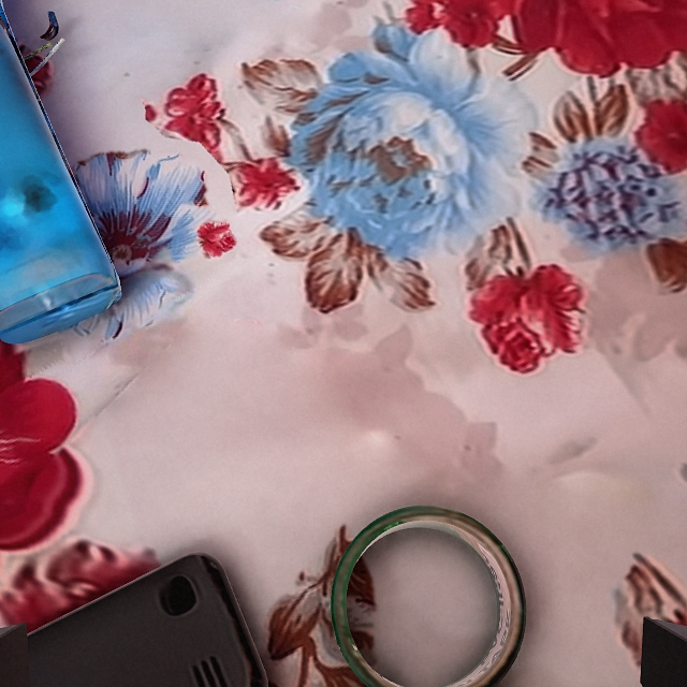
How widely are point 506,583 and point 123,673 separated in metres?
0.103

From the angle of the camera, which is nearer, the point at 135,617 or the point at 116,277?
the point at 135,617

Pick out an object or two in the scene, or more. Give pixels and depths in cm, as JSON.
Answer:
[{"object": "green tape roll", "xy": [515, 619], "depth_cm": 20.7}]

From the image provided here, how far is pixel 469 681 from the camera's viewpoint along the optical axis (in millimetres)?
207

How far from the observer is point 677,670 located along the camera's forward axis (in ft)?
0.346

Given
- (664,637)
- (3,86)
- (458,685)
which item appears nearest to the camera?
(664,637)

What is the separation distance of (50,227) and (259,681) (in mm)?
137

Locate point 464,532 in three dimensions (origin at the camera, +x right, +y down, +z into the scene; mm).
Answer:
(33, 52, 218)

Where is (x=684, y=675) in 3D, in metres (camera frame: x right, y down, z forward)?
(0.044, 0.043, 0.104)

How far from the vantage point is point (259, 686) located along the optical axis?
0.208 m

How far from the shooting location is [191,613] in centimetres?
21.3

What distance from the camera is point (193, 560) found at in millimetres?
218

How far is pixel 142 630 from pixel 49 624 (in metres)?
0.025

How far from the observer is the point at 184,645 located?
21.0 centimetres

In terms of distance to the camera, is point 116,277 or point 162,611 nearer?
point 162,611

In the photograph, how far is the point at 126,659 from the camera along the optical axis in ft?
0.686

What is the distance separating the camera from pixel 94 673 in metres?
0.208
